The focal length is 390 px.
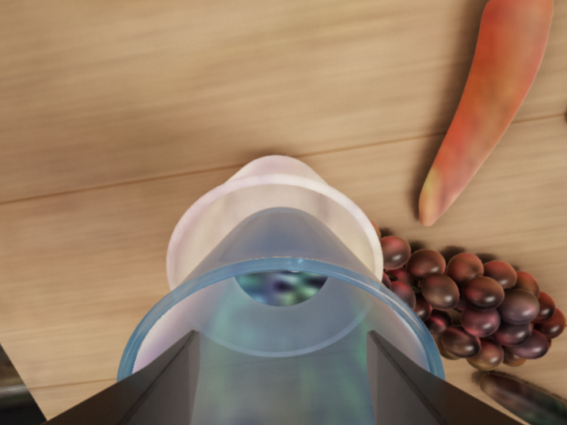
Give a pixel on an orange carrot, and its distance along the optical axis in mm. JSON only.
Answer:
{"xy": [527, 26], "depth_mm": 174}

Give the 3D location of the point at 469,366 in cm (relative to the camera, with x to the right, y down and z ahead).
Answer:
(14.4, 11.8, 30.2)

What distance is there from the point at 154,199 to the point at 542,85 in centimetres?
23.0

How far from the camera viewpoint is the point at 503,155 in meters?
0.230

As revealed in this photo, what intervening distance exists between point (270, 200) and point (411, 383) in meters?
0.161

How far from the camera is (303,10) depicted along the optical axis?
0.648ft

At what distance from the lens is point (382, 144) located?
0.745 feet

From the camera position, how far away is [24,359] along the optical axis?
0.297 m

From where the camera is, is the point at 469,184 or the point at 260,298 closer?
the point at 260,298

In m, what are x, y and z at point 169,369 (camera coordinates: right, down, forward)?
(-0.027, 0.037, 0.092)

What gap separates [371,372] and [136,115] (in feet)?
0.595

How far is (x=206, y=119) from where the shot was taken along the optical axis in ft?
0.723

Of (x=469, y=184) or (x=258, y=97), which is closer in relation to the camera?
(x=258, y=97)

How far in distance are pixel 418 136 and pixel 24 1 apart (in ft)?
0.713

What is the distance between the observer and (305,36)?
0.203 m

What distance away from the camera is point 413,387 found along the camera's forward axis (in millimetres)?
83

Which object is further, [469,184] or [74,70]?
[469,184]

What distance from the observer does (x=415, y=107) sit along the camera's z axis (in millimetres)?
218
